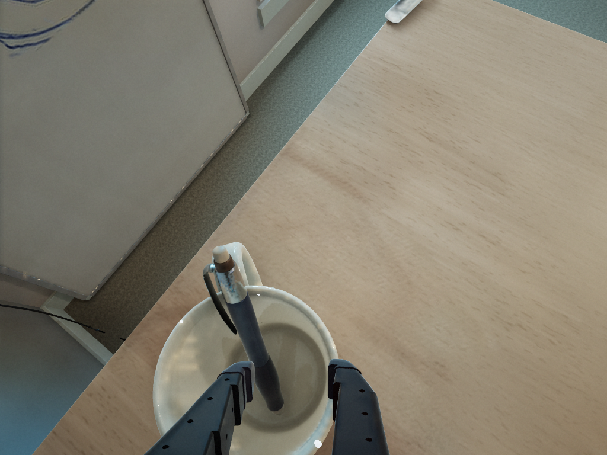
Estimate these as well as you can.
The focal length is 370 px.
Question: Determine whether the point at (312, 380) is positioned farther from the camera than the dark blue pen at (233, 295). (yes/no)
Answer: Yes

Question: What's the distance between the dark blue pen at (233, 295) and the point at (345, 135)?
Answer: Roughly 20.0 centimetres

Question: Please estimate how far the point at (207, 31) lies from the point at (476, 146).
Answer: Roughly 99.9 centimetres

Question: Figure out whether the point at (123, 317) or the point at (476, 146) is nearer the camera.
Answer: The point at (476, 146)

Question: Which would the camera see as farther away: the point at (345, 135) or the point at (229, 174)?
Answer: The point at (229, 174)

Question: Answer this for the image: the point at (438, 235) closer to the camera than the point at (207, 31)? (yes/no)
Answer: Yes

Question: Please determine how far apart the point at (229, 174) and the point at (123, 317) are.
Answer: Roughly 59.7 centimetres

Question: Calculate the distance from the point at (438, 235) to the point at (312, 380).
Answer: Roughly 13.7 centimetres

